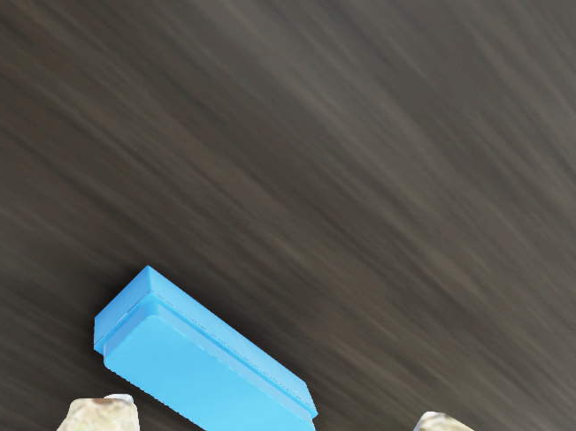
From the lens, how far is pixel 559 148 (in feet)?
0.524

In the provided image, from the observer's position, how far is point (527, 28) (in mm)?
145

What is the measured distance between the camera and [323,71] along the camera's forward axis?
0.138 m

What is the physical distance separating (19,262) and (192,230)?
0.039m

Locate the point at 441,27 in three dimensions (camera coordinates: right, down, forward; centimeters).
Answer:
(3.1, -3.8, 14.0)

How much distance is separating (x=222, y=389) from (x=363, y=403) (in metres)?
0.052

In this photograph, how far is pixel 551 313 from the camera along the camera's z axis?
0.182 metres

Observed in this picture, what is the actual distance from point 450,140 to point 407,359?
2.40 inches

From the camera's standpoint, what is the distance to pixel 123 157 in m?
0.135

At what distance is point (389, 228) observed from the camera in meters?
0.158

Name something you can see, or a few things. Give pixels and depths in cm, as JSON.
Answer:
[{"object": "blue toy brick", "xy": [148, 317], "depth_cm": 13.2}]

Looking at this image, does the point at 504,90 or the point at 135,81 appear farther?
the point at 504,90

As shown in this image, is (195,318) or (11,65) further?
(195,318)

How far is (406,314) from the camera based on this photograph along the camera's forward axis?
0.559 ft

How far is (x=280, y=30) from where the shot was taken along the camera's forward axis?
0.433 ft

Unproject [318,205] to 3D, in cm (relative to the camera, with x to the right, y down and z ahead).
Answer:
(0.7, -0.2, 15.1)

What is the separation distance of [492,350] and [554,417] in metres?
0.038
